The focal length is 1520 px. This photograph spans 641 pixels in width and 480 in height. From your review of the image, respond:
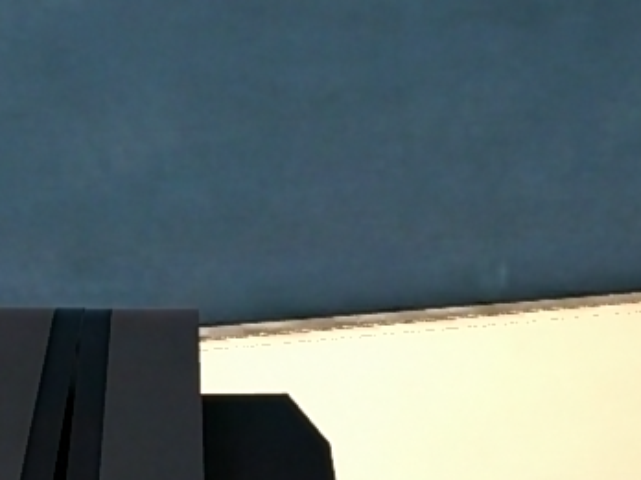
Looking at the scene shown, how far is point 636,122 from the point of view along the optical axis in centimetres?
22.7

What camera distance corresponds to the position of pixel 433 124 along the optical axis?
22.6 centimetres

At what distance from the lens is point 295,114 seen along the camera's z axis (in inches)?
8.84

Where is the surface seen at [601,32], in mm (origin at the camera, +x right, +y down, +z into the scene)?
(39, -29, 217)

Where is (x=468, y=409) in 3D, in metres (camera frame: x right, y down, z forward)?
(0.025, 0.029, 0.261)

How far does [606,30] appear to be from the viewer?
21.7 cm

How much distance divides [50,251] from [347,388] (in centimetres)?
5.6

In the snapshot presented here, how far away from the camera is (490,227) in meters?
0.240

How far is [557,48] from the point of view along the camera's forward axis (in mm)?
218

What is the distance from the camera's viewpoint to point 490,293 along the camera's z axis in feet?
0.818

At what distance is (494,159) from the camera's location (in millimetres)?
231

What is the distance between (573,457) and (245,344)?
6.3 centimetres

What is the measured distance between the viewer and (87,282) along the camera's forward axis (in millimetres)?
245

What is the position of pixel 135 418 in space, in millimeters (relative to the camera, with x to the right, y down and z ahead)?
(-9, 9, 77)

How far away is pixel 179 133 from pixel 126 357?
0.146m

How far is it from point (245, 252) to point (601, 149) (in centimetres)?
5.7
